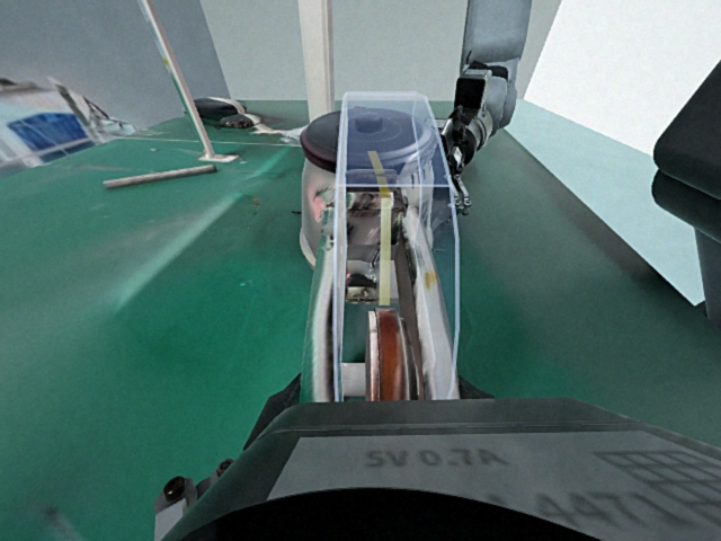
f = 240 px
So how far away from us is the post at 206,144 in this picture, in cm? 62.7 cm.
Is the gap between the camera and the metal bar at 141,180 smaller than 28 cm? No.
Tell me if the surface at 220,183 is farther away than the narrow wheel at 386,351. Yes.
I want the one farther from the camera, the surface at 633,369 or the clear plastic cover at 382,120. The surface at 633,369.
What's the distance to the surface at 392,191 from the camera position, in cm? 15.8 cm.
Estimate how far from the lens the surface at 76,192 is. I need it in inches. 20.4 in.
